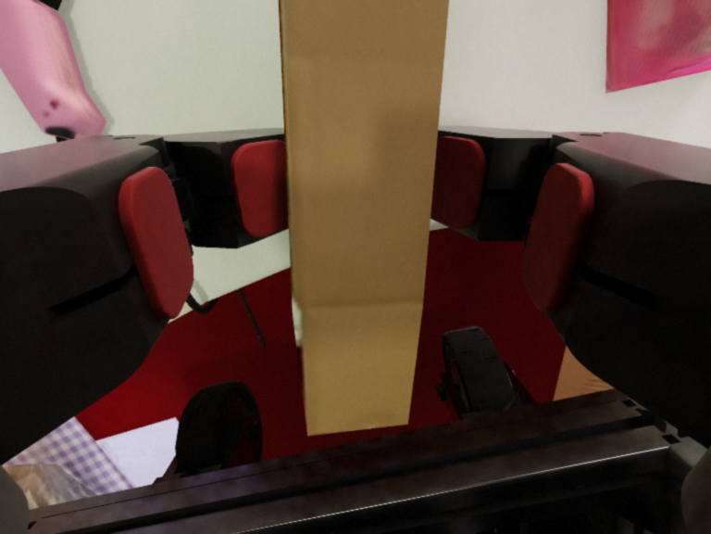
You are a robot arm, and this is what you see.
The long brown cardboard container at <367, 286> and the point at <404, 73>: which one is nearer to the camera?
The point at <404, 73>.
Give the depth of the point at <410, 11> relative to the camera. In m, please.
0.111 metres.
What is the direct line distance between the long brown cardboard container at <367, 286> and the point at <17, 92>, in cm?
20.3 centimetres.
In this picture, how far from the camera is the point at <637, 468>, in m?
0.191 metres.
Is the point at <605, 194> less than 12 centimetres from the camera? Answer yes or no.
Yes.
